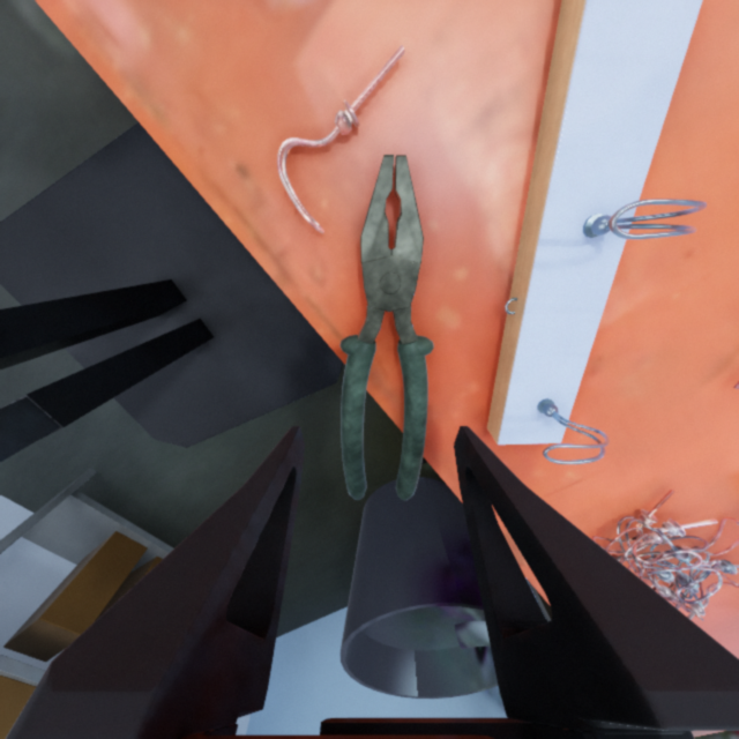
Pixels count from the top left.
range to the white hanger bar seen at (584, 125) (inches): 3.6
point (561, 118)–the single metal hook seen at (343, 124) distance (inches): 2.9
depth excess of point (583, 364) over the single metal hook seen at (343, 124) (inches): 1.2
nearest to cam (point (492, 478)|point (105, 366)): point (492, 478)
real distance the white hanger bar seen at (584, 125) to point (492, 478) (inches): 4.7
